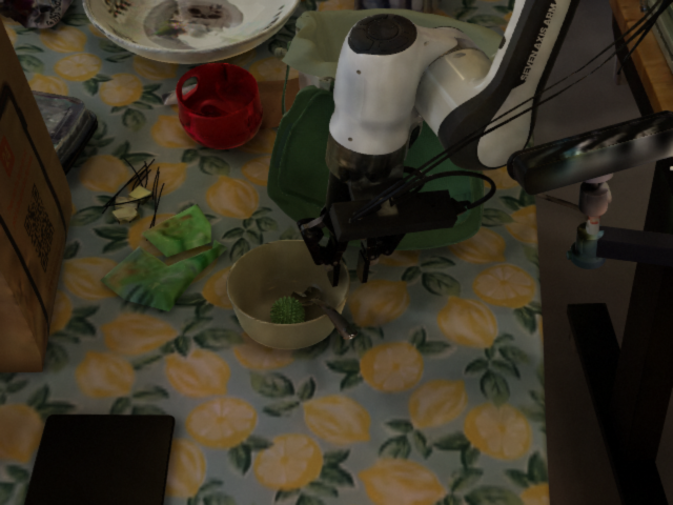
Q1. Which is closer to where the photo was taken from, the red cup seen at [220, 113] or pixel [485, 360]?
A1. It looks like pixel [485, 360] is nearer.

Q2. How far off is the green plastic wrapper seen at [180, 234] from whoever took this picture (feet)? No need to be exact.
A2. Its depth is about 6 feet.

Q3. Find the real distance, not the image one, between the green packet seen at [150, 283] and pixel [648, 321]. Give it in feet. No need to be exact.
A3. Around 3 feet.

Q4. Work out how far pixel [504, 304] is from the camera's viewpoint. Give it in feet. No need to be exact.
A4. It's roughly 6 feet from the lens.

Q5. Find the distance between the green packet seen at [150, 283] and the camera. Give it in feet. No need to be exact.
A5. Estimated at 6 feet.

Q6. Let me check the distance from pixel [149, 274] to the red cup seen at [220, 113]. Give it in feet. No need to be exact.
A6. About 1 foot, straight-line.

